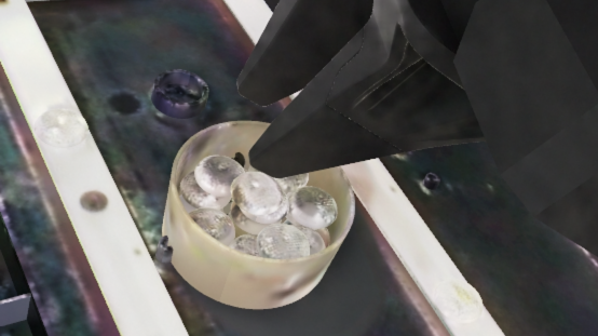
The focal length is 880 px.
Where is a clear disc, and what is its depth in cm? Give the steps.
Location: (307, 204)
Edges: (289, 207), (336, 207)
Apparent size = 336 - 289 = 47 px
True size ~ 1.5 cm
Distance = focal length * true size / apparent size = 880 * 1.5 / 47 = 28.1 cm
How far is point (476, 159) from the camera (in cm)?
33.0
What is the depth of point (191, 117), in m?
0.30
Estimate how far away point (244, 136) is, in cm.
27.6
